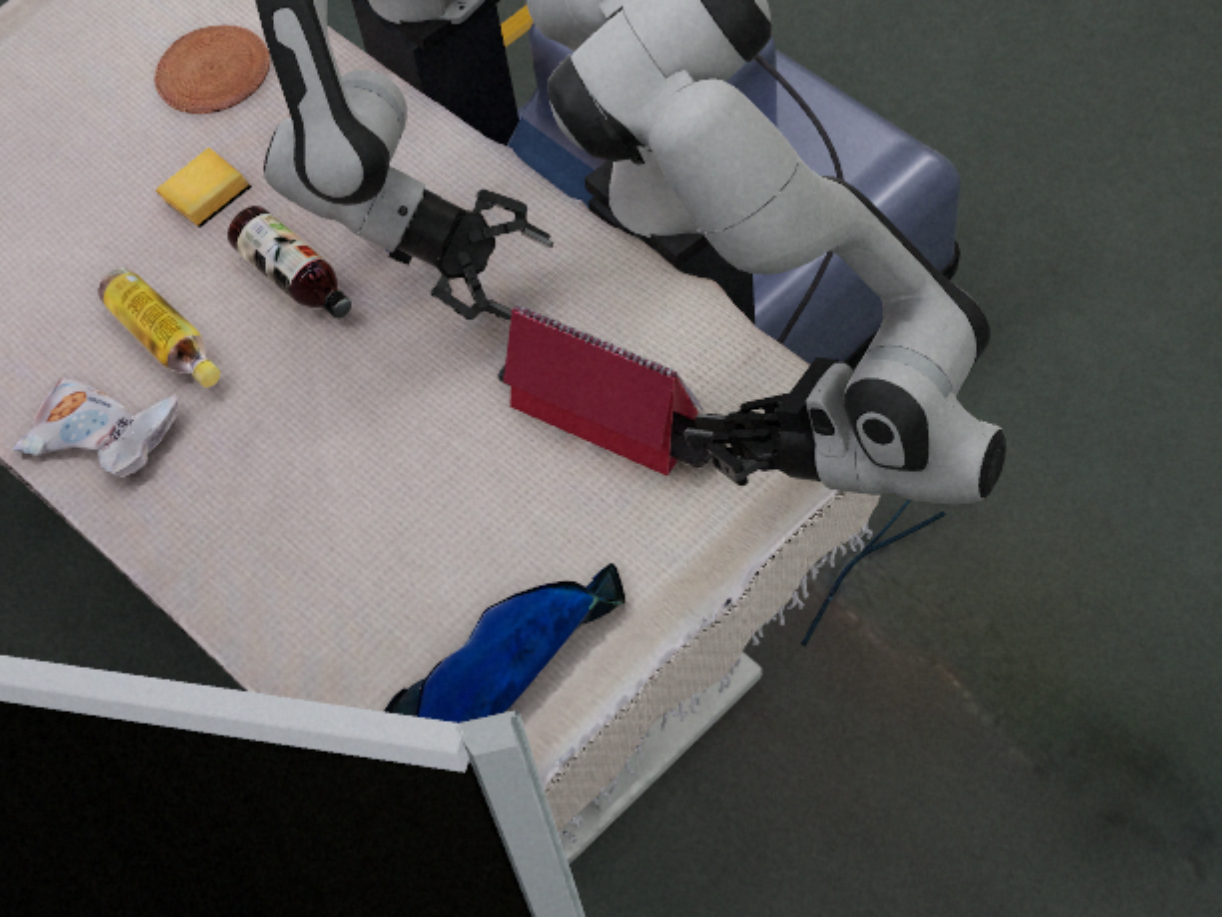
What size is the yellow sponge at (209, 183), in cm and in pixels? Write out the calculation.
Physical span ≈ 9.1 cm
Edge pixels: (176, 210), (231, 166)
Span in the image = √((231 − 176)² + (210 − 166)²) = 70 px
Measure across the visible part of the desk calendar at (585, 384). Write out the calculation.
Physical span ≈ 20.7 cm
Edge pixels: (507, 350), (670, 422)
Span in the image = √((670 − 507)² + (422 − 350)²) = 178 px
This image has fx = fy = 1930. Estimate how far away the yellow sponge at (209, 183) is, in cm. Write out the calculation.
Distance from the camera = focal length × physical span ÷ span in the image = 1930 × 9.1 ÷ 70 = 250.9 cm
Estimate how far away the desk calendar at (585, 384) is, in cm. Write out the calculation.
Distance from the camera = focal length × physical span ÷ span in the image = 1930 × 20.7 ÷ 178 = 224.4 cm
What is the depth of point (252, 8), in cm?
262.6
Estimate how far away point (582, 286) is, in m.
2.315
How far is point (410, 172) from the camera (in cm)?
244.0
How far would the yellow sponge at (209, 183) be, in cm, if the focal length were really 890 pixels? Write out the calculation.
Distance from the camera = focal length × physical span ÷ span in the image = 890 × 9.1 ÷ 70 = 115.7 cm
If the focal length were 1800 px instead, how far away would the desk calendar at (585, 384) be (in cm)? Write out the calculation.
Distance from the camera = focal length × physical span ÷ span in the image = 1800 × 20.7 ÷ 178 = 209.3 cm
